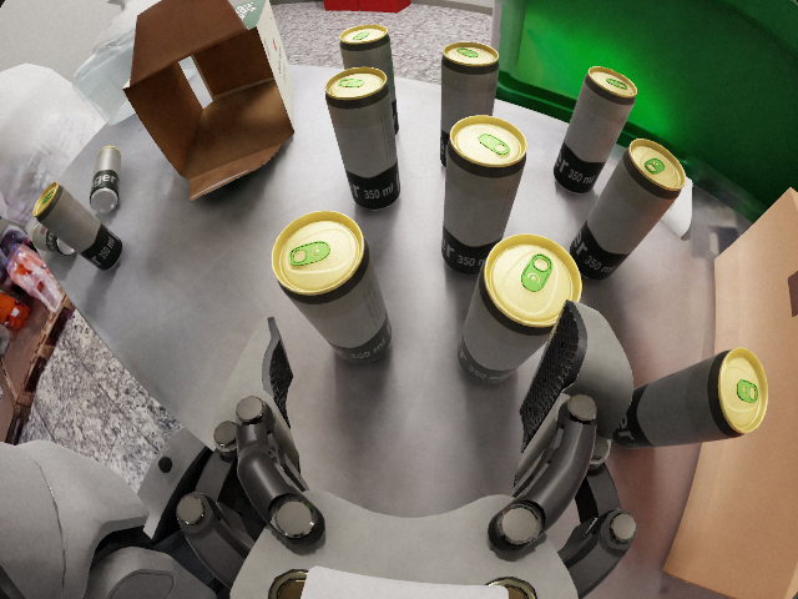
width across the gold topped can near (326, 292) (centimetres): 5.1
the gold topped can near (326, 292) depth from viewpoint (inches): 7.0
